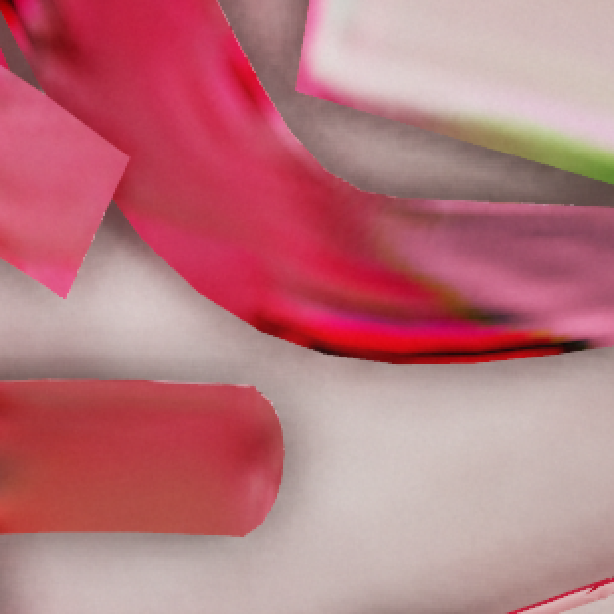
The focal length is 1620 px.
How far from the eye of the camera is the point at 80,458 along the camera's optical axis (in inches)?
5.01

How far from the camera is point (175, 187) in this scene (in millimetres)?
134

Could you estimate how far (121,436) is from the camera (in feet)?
0.418

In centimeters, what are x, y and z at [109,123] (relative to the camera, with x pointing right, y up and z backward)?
(-1.6, 1.5, -13.3)

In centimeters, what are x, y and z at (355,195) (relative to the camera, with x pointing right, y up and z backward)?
(0.4, 0.9, -13.1)

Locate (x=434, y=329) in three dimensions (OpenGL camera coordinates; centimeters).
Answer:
(1.1, -0.2, -13.6)

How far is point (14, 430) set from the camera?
0.127m

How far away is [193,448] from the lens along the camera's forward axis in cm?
12.8

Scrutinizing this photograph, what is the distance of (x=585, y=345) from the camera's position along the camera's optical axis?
13.6 centimetres

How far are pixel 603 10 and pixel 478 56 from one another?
0.41 inches

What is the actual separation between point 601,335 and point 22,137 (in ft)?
0.163

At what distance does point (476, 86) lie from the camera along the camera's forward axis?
0.134 meters

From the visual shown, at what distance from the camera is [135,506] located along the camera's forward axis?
0.128 metres

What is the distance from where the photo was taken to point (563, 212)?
0.132m
